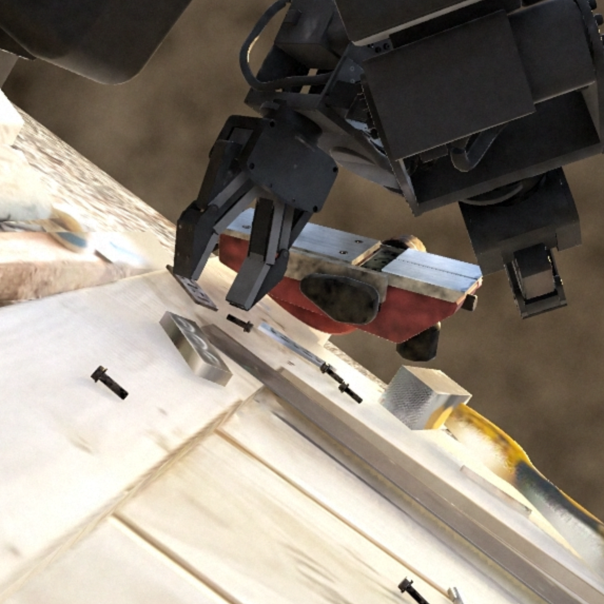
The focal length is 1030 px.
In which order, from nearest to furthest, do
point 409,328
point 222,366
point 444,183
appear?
point 444,183 < point 222,366 < point 409,328

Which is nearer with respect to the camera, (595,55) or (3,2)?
(595,55)

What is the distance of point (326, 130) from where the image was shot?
2.561ft

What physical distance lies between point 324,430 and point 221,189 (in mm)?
200

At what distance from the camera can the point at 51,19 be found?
0.897 metres

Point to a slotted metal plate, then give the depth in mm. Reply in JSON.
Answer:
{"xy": [183, 281], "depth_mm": 922}

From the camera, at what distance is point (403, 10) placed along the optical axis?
366 millimetres

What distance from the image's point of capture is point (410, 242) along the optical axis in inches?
41.13

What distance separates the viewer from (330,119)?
0.750m

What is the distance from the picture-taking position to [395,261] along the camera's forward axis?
993 millimetres

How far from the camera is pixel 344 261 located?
3.245 feet

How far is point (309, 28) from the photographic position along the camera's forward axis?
2.583ft

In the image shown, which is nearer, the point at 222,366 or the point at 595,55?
the point at 595,55

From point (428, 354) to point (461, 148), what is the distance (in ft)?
1.870

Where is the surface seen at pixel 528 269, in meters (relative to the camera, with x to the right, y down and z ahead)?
(0.115, -0.017, 0.520)

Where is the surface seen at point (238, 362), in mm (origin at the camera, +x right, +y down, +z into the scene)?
(-50, 47, 810)

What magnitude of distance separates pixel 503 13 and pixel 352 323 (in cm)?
58.8

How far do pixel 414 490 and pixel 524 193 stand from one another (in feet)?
1.150
